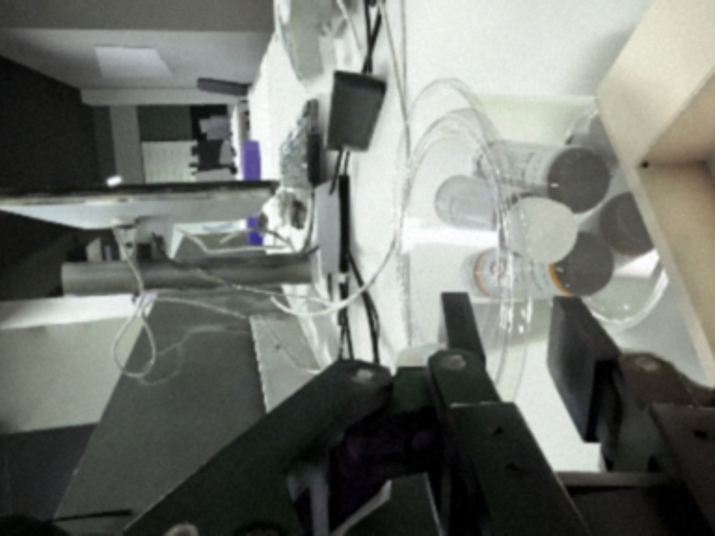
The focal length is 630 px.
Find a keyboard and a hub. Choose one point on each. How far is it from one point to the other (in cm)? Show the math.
Keyboard: at (304, 123), depth ≈ 106.3 cm
Hub: at (360, 114), depth ≈ 63.1 cm
Difference in the image plane ≈ 14.3 cm
Depth difference = 106.3 - 63.1 = 43.2 cm
Total distance = sqrt(difference in the image plane^2 + depth difference^2) = sqrt(14.3^2 + 43.2^2) = 45.5 cm
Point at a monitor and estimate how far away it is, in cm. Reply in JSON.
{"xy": [86, 198], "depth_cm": 81.6}
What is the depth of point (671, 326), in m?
0.233
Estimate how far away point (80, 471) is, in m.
0.925
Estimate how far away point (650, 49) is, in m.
0.192
